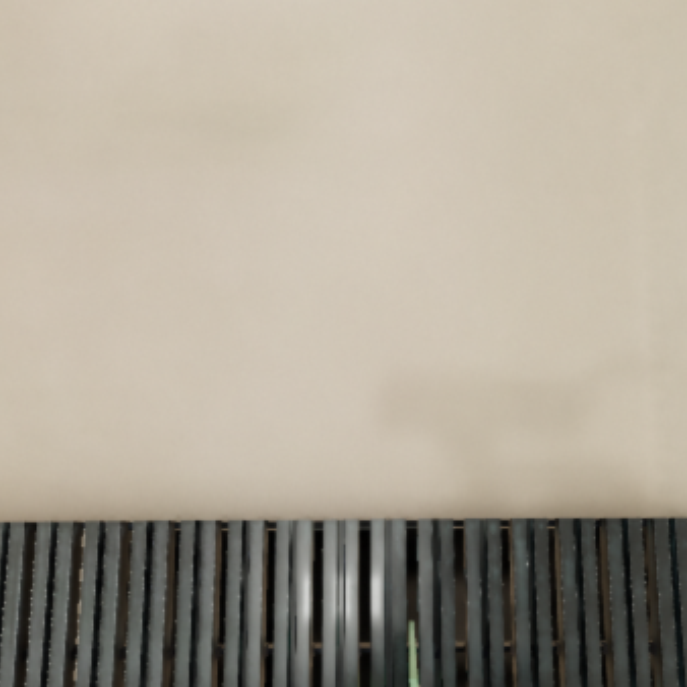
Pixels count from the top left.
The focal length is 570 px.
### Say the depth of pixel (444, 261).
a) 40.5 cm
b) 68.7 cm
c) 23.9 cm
c)

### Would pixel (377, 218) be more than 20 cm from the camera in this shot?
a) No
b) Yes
b)

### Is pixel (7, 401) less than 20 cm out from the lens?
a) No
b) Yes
a)

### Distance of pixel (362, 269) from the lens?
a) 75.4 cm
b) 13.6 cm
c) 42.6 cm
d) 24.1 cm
d)

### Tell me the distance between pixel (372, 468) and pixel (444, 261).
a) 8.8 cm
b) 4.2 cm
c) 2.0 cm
a)

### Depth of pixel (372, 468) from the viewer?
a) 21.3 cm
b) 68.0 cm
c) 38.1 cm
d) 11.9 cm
a)

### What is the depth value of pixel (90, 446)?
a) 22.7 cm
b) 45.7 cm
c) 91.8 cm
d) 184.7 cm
a)

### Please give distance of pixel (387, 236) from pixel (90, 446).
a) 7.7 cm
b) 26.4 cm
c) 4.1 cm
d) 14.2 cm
d)

